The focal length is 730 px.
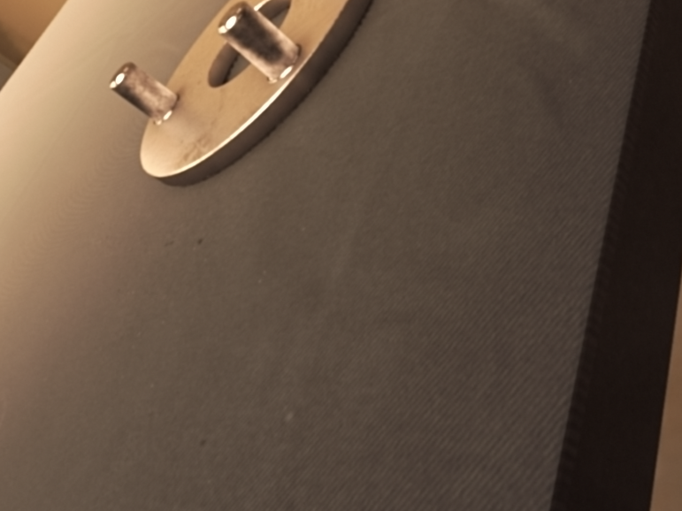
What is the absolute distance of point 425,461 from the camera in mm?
128

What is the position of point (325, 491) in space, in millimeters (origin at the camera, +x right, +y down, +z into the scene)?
(-2, 44, 142)

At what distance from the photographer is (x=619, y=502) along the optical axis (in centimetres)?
11.9

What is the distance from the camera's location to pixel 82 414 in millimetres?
240

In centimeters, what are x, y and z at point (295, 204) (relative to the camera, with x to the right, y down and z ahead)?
(-1.3, -1.5, 21.3)

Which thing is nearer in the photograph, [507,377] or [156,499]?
[507,377]

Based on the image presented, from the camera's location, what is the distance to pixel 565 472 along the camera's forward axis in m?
0.110

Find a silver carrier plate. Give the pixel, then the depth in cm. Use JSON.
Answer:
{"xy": [195, 121], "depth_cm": 29.3}

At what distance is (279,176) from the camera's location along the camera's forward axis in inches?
9.08

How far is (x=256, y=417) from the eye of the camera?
171 millimetres

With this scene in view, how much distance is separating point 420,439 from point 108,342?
0.155 metres

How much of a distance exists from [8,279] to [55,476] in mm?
194

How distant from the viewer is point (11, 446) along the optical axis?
26.8 centimetres

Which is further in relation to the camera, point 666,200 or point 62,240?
point 62,240

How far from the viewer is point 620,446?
0.121 m

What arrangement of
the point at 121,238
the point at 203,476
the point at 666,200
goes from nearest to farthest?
the point at 666,200 < the point at 203,476 < the point at 121,238

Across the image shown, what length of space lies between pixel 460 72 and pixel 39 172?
380mm

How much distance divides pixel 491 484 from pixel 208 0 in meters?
0.378
